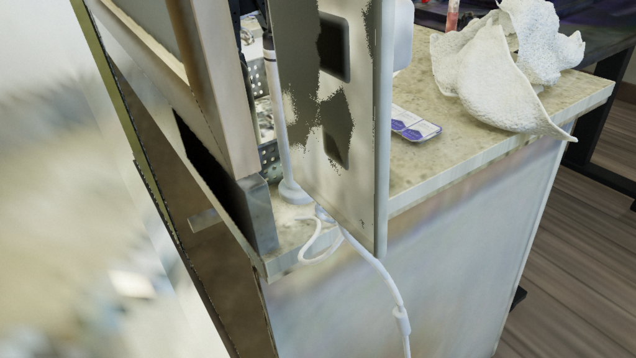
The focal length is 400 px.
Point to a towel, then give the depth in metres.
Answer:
(460,68), 0.529 metres

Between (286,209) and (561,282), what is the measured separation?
49.81 inches

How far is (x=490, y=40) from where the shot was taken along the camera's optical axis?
535mm

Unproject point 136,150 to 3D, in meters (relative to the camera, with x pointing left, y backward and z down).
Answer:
(0.953, -2.114, -0.148)

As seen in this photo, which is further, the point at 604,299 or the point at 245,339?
the point at 604,299

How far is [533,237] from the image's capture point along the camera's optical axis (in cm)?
77.7

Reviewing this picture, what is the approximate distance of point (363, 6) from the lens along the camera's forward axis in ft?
0.39

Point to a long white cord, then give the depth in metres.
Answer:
(404, 329), 0.326 metres

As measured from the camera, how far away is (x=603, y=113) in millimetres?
1493

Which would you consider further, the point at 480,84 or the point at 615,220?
the point at 615,220

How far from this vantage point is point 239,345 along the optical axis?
1.09m

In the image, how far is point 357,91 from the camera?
0.456ft

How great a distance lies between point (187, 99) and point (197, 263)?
1093 mm

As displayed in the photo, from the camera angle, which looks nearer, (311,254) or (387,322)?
(311,254)

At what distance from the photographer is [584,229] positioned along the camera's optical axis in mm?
1494

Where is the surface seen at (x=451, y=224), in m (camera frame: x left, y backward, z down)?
(-0.189, -0.568, 0.063)

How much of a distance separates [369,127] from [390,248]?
0.39 meters

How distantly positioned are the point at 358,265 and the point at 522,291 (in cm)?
92.3

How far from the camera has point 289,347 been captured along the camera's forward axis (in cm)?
49.1
